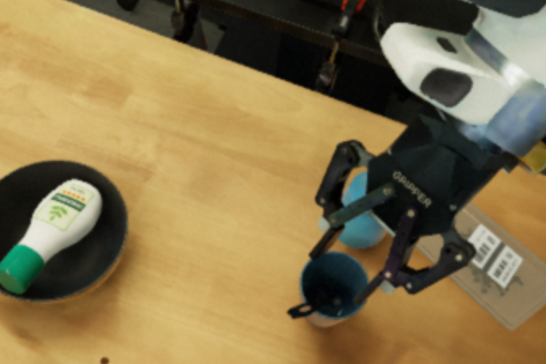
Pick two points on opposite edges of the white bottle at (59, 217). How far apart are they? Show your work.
Real size ≈ 6.1 cm
Edge pixels: (42, 200), (80, 238)
Size in pixels = √((80 − 42)² + (238 − 200)²) = 54 px
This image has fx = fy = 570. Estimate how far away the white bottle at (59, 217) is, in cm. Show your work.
Distance from the camera = focal length × real size / size in pixels = 570 × 6.1 / 54 = 64.4 cm
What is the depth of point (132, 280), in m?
0.691
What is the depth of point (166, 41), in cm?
82.9
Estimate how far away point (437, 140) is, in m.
0.397
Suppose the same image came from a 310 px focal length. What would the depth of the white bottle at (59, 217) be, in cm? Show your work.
Distance from the camera = focal length × real size / size in pixels = 310 × 6.1 / 54 = 35.0 cm
